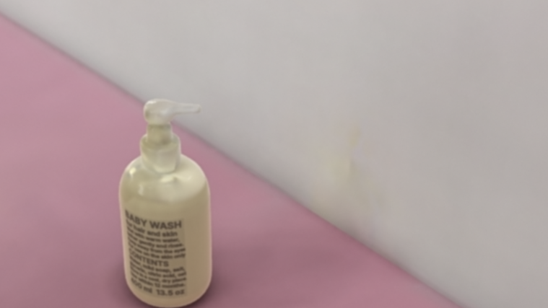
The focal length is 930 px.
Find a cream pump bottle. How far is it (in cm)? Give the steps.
Pixel: (163, 219)
Edge pixels: (122, 233), (210, 229)
Apparent size = sqrt((210 - 122)^2 + (233 - 229)^2) = 88 px
True size: about 7.0 cm
Distance from the camera = focal length * true size / apparent size = 930 * 7.0 / 88 = 74.0 cm
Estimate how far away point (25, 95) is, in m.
1.040
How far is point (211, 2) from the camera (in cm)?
87.9
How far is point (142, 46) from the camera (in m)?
0.992
